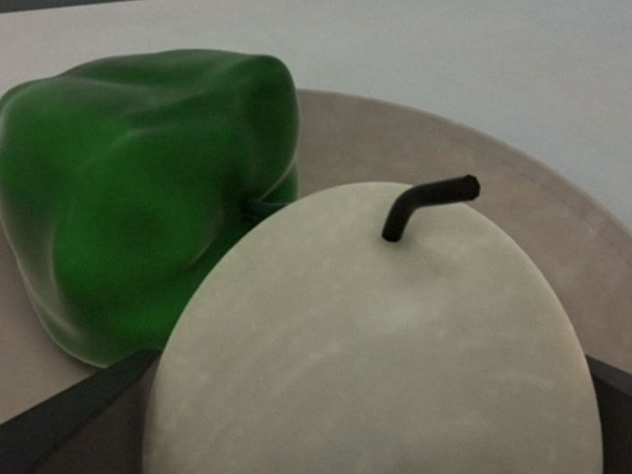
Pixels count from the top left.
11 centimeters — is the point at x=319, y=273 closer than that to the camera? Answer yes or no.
Yes.
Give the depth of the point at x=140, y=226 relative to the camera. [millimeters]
124
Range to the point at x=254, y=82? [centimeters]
13.7
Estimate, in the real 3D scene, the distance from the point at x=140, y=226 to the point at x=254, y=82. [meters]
0.044
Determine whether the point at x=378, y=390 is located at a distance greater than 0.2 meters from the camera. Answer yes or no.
No.
